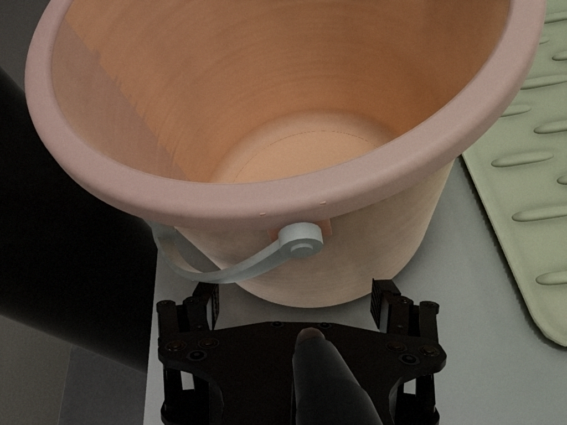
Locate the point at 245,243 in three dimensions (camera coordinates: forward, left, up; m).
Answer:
(0.173, 0.015, -0.012)

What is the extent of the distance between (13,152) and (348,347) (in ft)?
0.687

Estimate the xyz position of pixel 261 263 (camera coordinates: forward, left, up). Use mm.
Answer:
(141, 7, -16)

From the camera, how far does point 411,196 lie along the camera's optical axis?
0.170m

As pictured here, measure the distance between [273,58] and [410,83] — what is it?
0.090 metres

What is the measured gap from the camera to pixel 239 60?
287 millimetres

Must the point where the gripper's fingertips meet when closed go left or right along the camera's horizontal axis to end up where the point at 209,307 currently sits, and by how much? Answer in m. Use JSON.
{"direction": "left", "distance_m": 0.036}

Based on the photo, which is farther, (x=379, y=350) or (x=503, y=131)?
(x=503, y=131)

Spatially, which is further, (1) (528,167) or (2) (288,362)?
(1) (528,167)

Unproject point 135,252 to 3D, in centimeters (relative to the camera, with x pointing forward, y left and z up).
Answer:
(36.8, 12.1, -3.2)

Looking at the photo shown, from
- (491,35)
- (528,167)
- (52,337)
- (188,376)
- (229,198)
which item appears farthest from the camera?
(52,337)

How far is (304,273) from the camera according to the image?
0.201 m

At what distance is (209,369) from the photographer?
0.129 metres

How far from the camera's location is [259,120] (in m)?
0.329

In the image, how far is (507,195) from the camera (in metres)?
0.279

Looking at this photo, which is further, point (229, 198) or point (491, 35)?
point (491, 35)

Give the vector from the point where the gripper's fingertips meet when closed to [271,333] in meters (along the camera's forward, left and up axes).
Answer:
(-0.063, 0.009, -0.002)

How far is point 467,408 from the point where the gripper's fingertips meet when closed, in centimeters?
10.9

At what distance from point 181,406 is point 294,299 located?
0.357ft

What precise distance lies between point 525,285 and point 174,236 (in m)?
0.193

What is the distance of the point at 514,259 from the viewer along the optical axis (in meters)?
0.255

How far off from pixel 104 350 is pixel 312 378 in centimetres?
42.0

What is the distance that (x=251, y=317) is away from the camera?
0.899ft

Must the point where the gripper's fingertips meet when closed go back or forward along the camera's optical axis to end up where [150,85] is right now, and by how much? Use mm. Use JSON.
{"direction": "forward", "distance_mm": 33}

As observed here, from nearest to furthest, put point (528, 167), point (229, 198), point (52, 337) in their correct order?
1. point (229, 198)
2. point (528, 167)
3. point (52, 337)

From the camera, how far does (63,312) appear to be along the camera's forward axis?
33.4 cm

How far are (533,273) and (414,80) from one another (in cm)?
12.8
